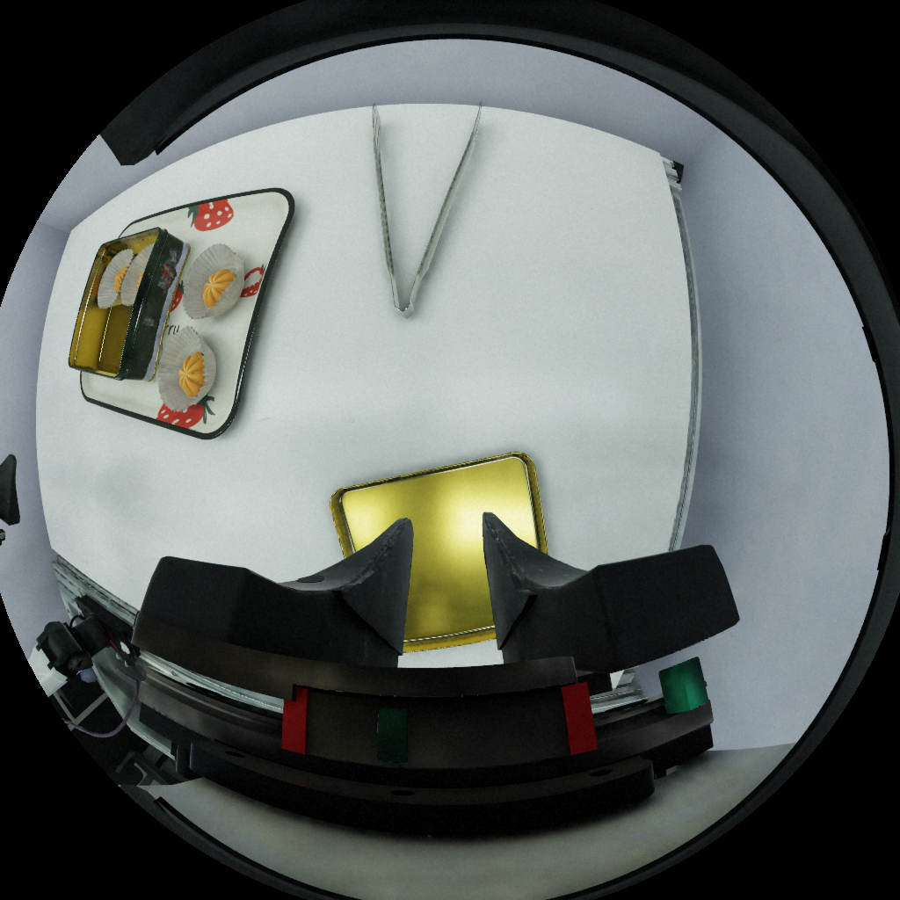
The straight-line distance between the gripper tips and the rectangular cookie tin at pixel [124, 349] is 14.1 in.
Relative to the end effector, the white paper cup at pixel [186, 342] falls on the left.
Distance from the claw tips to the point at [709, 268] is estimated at 16.9 in.
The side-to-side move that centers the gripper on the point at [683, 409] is 9.5 in right.
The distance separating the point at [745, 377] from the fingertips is 13.5 in.
